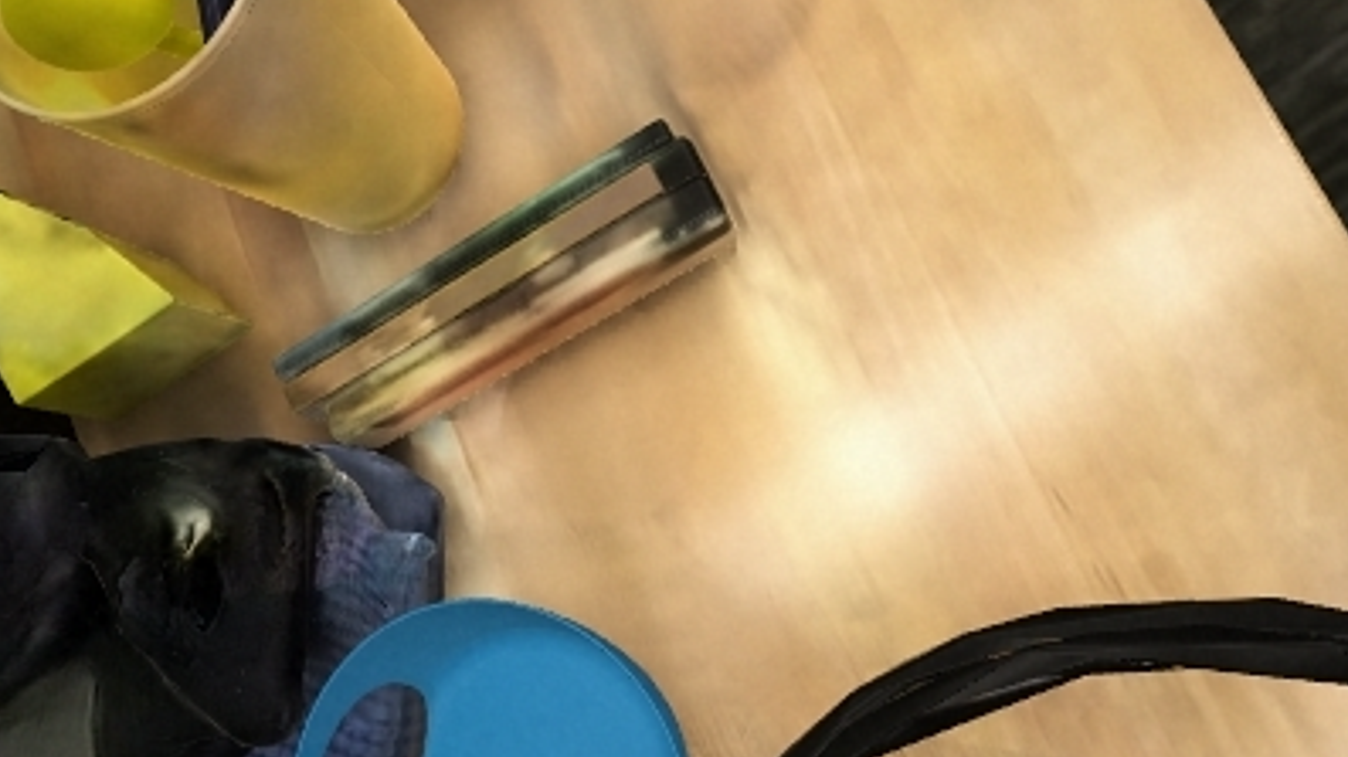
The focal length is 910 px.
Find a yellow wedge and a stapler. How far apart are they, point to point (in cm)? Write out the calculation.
Yellow wedge: at (49, 334), depth: about 31.1 cm
Stapler: at (521, 256), depth: about 28.2 cm
Offset across the image: about 16.7 cm
Depth offset = 31.1 - 28.2 = 2.9 cm
Total distance = sqrt(offset across the image^2 + depth offset^2) = sqrt(16.7^2 + 2.9^2) = 16.9 cm
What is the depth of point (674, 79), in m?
0.301
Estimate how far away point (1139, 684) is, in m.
0.252
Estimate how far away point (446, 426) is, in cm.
31.3
